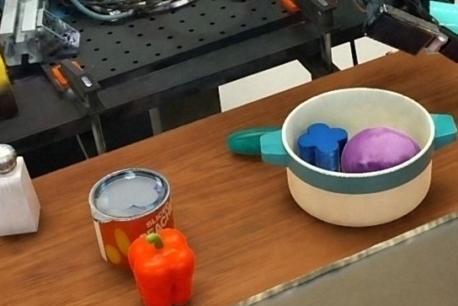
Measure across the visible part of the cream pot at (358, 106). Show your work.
Real size: about 13.0 cm
Edge pixels: (284, 123), (429, 186)
Apparent size = sqrt((429 - 284)^2 + (186 - 123)^2) = 158 px
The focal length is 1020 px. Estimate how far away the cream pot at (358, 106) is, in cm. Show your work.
Distance = focal length * real size / apparent size = 1020 * 13.0 / 158 = 83.9 cm
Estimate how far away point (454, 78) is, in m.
0.987
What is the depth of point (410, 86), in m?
0.984
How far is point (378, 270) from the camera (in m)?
0.579
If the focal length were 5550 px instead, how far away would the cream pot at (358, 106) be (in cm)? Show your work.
Distance = focal length * real size / apparent size = 5550 * 13.0 / 158 = 456.6 cm
